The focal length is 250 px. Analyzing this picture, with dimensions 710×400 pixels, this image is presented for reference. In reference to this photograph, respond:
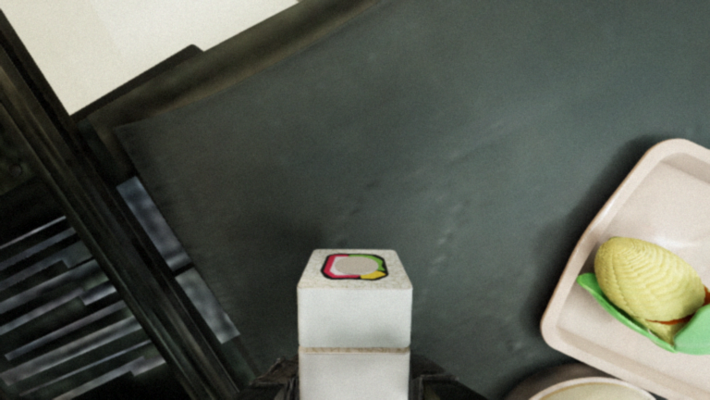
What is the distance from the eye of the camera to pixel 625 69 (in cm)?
14.8

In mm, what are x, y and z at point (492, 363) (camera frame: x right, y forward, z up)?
(101, 181, -120)

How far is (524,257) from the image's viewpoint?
0.17 metres

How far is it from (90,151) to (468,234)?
25.1cm

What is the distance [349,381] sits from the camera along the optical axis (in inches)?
3.23

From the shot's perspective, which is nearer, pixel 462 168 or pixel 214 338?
pixel 462 168

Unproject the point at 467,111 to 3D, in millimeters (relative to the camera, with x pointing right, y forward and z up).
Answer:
(70, 152, 55)

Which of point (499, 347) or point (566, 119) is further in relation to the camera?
point (499, 347)

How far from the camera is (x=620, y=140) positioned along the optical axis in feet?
0.51

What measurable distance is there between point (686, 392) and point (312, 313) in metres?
0.28

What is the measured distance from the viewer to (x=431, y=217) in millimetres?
163

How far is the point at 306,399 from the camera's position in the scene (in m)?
0.08

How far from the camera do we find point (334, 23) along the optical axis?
14.6 centimetres

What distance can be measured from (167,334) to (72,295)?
8.0 cm

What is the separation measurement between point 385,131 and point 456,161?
4.9cm

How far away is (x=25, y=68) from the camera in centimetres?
14.6
